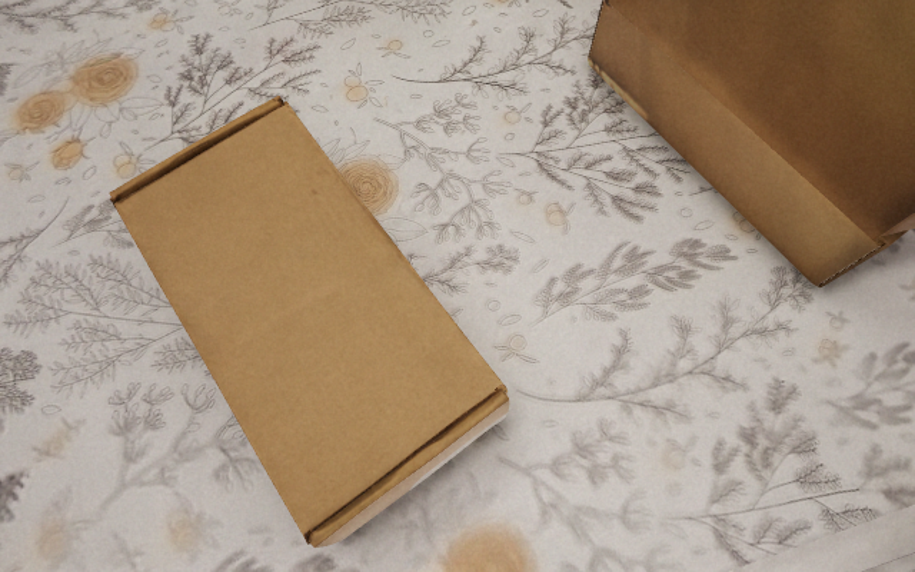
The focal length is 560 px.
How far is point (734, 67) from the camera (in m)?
0.254
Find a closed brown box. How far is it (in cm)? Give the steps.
Pixel: (383, 379)
Edge pixels: (210, 374), (408, 260)
Size in pixels = sqrt((408 - 210)^2 + (374 - 260)^2) = 228 px
True size ≈ 9.2 cm
Depth = focal length * true size / size in pixels = 560 * 9.2 / 228 = 22.6 cm
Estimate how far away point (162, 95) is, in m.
0.339
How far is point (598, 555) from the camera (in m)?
0.243
